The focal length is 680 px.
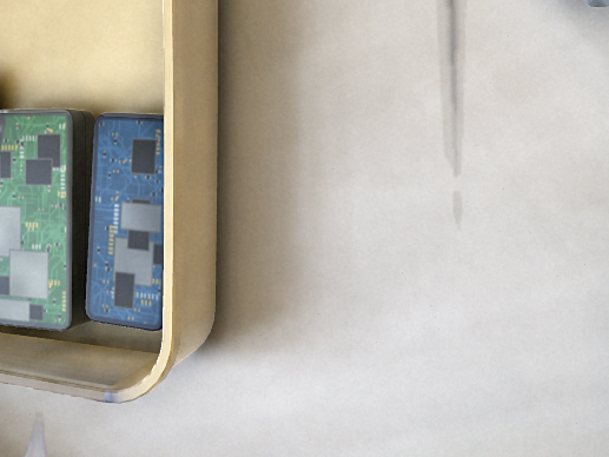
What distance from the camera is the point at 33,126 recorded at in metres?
0.242

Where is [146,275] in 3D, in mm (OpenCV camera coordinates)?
(-54, 15, 233)

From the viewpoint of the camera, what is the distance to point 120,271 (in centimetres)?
23.6

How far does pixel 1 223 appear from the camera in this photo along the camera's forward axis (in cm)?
25.1

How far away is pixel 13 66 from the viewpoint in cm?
26.1

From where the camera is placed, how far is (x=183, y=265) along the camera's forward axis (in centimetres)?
21.5

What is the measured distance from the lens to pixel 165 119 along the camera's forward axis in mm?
201

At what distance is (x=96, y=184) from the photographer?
0.236 metres

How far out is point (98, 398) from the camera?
0.218 meters

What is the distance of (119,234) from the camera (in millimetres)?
235

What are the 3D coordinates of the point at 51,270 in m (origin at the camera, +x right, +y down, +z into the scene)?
(-0.091, 0.014, 0.245)
